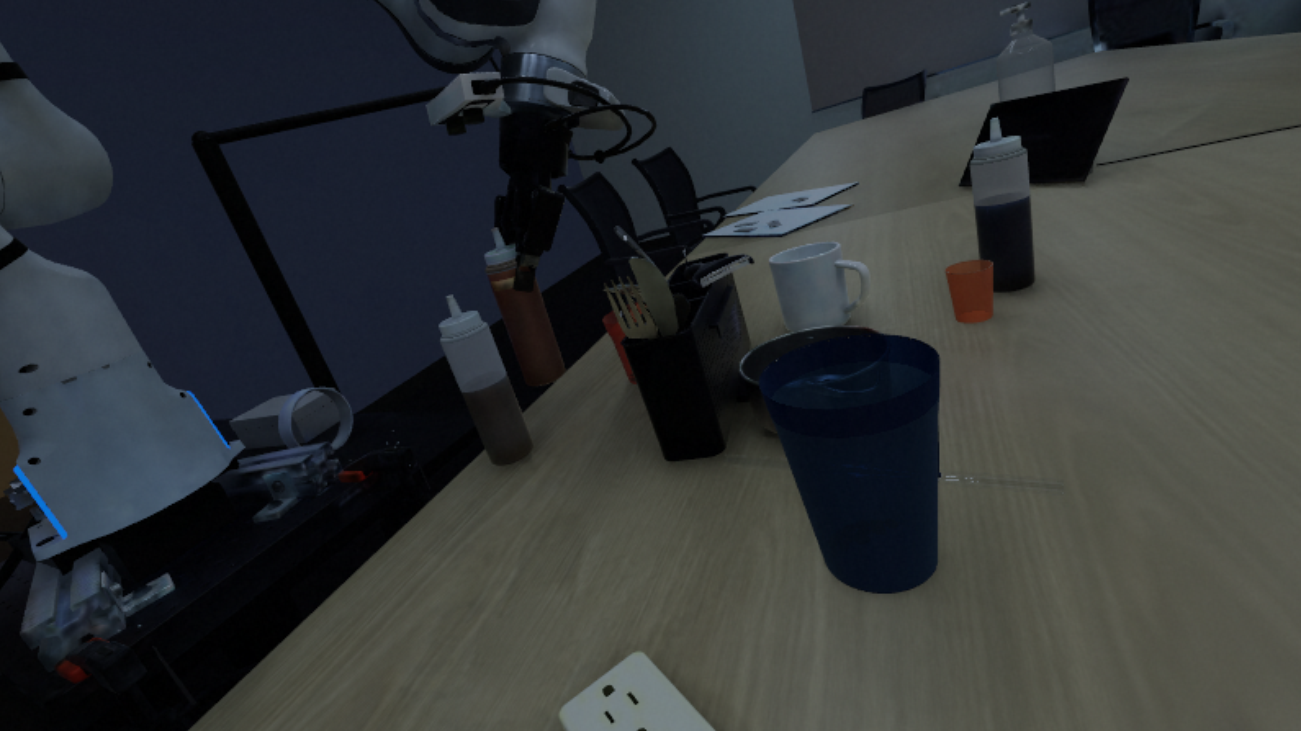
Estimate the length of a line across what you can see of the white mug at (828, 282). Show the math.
Physical span: about 9.8 cm
Opposite edges: (777, 296), (868, 273)
Span in pixels = sqrt((868 - 777)^2 + (296 - 273)^2) = 94 px
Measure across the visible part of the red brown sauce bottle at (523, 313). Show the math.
Physical span: about 14.0 cm
Opposite edges: (505, 262), (549, 382)
Span in pixels = sqrt((549 - 505)^2 + (382 - 262)^2) = 128 px
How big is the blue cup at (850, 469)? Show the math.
Physical span: about 13.5 cm
Opposite edges: (848, 335), (852, 586)
Span in pixels = sqrt((852 - 848)^2 + (586 - 335)^2) = 251 px
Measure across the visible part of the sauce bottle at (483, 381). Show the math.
Physical span: about 14.1 cm
Opposite edges: (463, 331), (515, 462)
Span in pixels = sqrt((515 - 463)^2 + (462 - 331)^2) = 141 px
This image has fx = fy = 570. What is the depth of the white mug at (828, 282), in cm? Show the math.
Depth = focal length * physical span / span in pixels = 570 * 9.8 / 94 = 59.4 cm
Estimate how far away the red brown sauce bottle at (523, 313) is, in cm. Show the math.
Depth = focal length * physical span / span in pixels = 570 * 14.0 / 128 = 62.3 cm
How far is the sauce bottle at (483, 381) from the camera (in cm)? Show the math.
Depth = focal length * physical span / span in pixels = 570 * 14.1 / 141 = 57.0 cm
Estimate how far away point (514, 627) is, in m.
0.357
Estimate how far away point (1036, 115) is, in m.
0.988
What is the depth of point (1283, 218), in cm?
57.3
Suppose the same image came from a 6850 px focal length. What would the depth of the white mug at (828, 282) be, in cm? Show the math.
Depth = focal length * physical span / span in pixels = 6850 * 9.8 / 94 = 714.1 cm
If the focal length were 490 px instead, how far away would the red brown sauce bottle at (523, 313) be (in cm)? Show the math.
Depth = focal length * physical span / span in pixels = 490 * 14.0 / 128 = 53.6 cm
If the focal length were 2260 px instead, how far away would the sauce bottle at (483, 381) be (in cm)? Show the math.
Depth = focal length * physical span / span in pixels = 2260 * 14.1 / 141 = 226.0 cm
